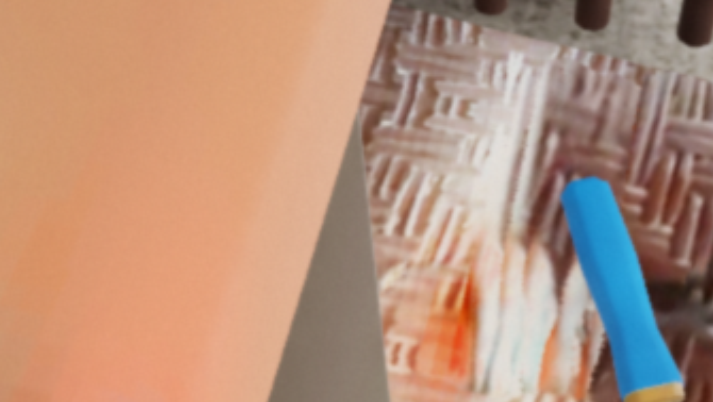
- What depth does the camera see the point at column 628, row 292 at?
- 0.466 metres
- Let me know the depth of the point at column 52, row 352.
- 0.116 metres
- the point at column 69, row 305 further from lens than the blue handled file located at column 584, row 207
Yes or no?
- No
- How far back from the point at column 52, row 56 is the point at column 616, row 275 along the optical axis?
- 0.336 metres
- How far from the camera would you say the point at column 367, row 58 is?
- 0.182 metres
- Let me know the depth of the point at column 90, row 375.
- 0.116 metres
